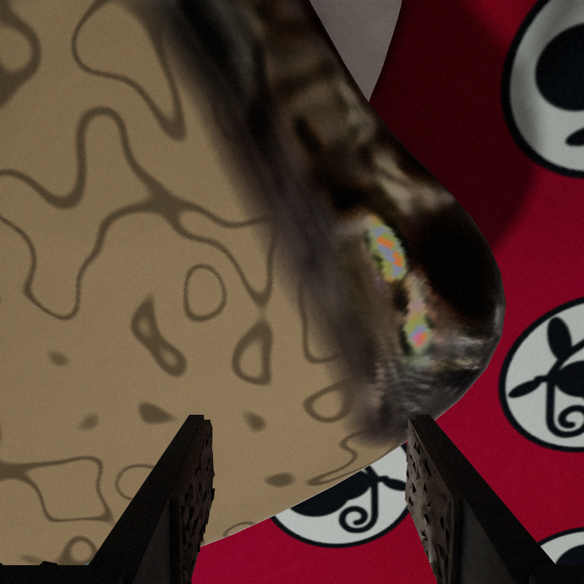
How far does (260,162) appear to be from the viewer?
206 millimetres

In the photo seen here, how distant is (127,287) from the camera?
22.6 centimetres

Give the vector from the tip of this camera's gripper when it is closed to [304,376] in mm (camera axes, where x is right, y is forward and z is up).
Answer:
(0, 79, 12)

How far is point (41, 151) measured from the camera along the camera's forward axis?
20.5cm

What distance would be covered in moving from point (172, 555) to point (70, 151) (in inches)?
5.75

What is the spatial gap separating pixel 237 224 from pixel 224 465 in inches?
4.61

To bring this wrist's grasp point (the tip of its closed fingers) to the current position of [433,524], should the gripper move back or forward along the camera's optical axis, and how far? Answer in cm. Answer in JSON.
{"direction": "back", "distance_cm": 3.1}

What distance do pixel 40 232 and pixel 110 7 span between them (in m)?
0.084

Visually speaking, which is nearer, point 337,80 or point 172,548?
point 172,548

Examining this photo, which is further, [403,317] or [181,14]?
[403,317]

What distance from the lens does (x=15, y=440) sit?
0.838 feet

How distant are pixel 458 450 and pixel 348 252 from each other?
0.311 ft

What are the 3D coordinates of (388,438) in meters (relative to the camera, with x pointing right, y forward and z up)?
(0.044, 0.267, -0.067)

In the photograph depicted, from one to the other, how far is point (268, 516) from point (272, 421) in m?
0.074

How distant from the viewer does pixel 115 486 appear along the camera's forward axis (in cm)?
26.8

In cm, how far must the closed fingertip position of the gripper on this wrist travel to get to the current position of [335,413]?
8.9

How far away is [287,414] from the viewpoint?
0.250m

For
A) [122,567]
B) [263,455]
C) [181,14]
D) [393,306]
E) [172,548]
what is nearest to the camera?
[122,567]

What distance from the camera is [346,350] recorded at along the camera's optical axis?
231 mm

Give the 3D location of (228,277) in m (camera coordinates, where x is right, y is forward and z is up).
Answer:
(-0.024, 0.222, 0.005)

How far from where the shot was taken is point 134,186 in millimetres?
210

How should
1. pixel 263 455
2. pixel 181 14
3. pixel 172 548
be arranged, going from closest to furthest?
1. pixel 172 548
2. pixel 181 14
3. pixel 263 455

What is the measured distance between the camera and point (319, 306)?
0.224m

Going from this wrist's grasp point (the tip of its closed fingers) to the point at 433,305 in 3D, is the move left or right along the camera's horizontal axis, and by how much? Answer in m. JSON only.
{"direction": "right", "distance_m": 0.049}

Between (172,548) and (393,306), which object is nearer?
(172,548)

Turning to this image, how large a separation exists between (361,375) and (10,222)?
0.483ft

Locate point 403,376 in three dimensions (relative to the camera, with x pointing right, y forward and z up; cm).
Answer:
(4.5, 23.8, -3.4)
